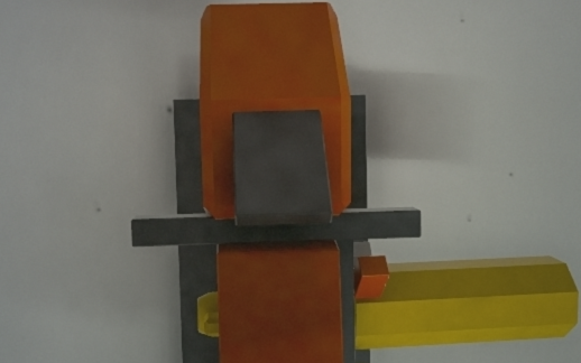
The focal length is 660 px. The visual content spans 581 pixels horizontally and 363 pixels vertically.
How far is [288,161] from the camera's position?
0.106 meters

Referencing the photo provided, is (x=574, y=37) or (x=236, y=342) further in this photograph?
(x=574, y=37)

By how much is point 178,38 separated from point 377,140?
0.067 meters

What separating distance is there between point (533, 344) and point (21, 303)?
6.23 inches

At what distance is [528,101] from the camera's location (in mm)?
206

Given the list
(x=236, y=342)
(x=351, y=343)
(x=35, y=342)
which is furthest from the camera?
(x=35, y=342)

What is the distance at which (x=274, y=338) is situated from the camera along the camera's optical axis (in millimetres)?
119

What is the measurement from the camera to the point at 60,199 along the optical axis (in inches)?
7.74

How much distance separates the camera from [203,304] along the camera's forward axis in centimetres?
15.1

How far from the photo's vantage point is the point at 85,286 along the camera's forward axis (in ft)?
0.655

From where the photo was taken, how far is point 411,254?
20.7cm

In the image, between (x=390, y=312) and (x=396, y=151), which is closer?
(x=390, y=312)

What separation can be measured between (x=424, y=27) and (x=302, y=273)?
110 millimetres

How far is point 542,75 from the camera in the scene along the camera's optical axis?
20.6cm

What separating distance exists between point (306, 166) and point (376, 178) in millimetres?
101

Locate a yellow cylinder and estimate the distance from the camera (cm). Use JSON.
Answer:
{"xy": [513, 287], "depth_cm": 15.5}

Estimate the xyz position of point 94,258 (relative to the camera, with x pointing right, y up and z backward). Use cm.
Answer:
(-5.9, -2.3, -19.9)

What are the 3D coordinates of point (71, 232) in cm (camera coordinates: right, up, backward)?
(-6.6, -1.5, -19.8)
